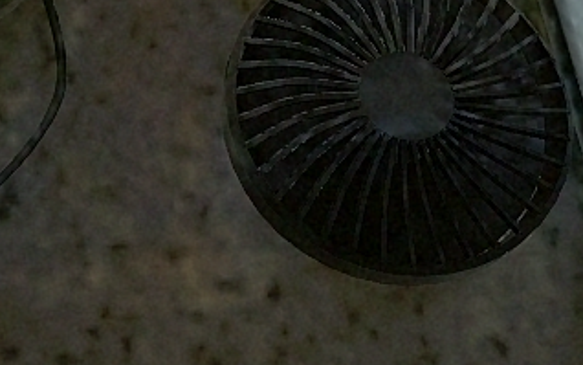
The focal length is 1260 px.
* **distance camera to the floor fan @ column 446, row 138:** 736 mm
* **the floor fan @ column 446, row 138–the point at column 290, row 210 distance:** 98 mm
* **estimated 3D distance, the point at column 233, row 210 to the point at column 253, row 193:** 72 mm
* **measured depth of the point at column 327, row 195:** 751 mm
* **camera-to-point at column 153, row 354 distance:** 763 mm
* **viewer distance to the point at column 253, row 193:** 724 mm
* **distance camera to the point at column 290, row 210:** 744 mm
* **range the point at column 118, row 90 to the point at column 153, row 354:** 166 mm
